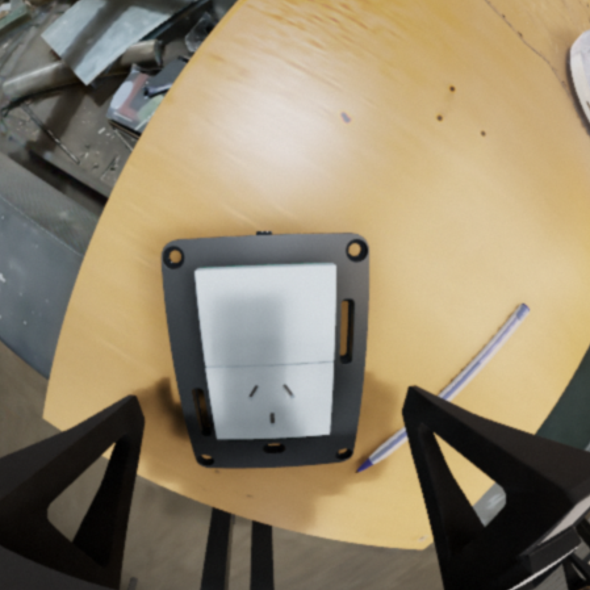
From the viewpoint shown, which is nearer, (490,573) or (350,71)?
(490,573)

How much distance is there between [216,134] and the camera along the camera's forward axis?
12.8cm

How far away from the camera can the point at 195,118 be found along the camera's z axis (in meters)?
0.12

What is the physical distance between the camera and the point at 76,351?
5.68 inches

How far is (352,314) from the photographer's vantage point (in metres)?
0.13

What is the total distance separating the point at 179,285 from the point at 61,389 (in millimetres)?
118

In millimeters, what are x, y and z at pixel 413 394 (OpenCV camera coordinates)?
(42, 36, 104)

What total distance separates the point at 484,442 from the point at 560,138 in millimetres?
205

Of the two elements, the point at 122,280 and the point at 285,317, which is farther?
the point at 122,280

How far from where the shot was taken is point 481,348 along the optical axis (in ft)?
0.54

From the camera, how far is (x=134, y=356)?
14.8 centimetres

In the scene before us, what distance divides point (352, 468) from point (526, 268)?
0.533 ft

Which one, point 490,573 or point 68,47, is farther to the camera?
point 68,47

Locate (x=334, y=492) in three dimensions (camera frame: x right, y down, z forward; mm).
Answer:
(27, 130, 181)

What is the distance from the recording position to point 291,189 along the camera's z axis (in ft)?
0.45

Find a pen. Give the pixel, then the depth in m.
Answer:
(480, 359), 0.161 m

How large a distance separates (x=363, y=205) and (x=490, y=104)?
10.4 cm

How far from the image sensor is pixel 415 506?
0.19 metres
